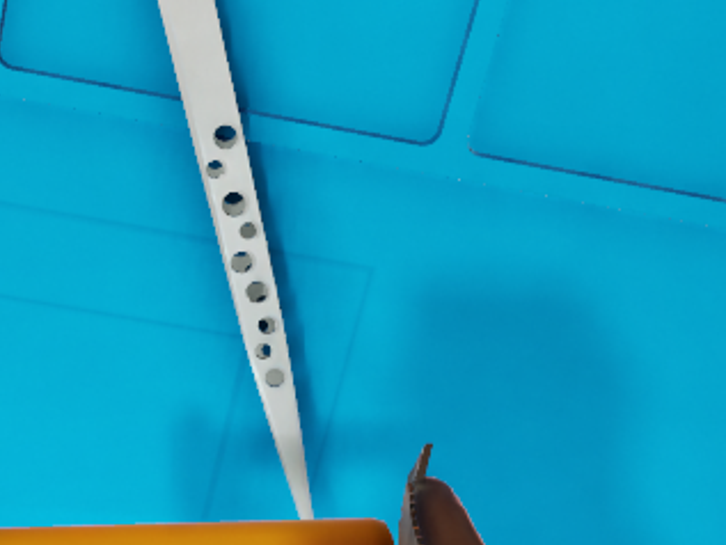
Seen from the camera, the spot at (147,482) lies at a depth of 22.2 cm.
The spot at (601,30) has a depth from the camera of 20.2 cm.
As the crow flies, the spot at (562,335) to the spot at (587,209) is 2.5 cm.
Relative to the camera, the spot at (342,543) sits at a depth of 11.8 cm.
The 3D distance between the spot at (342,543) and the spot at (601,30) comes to 11.8 cm.
